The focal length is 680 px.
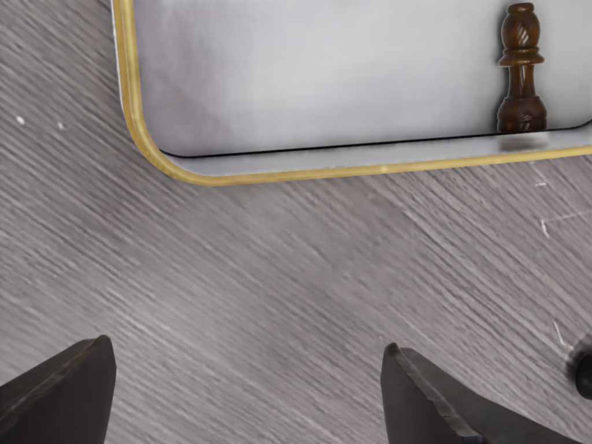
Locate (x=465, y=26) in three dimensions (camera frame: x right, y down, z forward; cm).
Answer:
(5.8, -6.7, 23.5)

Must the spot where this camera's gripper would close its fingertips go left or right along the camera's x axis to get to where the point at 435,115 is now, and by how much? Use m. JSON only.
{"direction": "right", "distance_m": 0.060}

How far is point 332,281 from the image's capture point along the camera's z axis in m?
0.25

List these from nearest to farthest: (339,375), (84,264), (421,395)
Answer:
(421,395) < (84,264) < (339,375)

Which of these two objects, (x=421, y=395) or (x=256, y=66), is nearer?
(x=421, y=395)

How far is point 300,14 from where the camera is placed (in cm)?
21.8

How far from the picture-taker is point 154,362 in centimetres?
23.8

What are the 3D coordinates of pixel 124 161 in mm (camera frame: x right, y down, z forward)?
(-55, -20, 220)

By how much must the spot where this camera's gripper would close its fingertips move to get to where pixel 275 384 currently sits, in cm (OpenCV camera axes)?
(0.4, 3.6, 11.0)

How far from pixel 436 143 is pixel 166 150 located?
3.56 inches

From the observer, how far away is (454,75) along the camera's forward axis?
0.780ft

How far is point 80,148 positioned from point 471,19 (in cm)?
13.8

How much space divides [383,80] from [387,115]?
12 mm

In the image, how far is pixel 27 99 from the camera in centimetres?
20.8

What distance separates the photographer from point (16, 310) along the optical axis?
221 millimetres

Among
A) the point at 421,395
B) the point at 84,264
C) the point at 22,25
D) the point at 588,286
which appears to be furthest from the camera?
the point at 588,286

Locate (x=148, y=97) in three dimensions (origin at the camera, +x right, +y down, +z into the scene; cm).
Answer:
(-4.6, -3.8, 21.1)

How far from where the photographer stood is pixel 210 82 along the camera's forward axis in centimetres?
21.5

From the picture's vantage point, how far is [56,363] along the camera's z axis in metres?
0.12

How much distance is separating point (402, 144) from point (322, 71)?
1.44 inches

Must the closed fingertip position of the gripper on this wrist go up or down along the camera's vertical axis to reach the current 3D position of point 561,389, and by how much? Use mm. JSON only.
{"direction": "down", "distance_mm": 48}

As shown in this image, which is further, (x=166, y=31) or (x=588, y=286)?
(x=588, y=286)

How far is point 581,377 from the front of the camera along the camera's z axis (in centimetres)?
27.9

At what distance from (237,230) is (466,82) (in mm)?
96

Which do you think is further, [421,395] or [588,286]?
[588,286]

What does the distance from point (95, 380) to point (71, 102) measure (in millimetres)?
108

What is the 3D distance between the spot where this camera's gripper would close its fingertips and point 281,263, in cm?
10.0
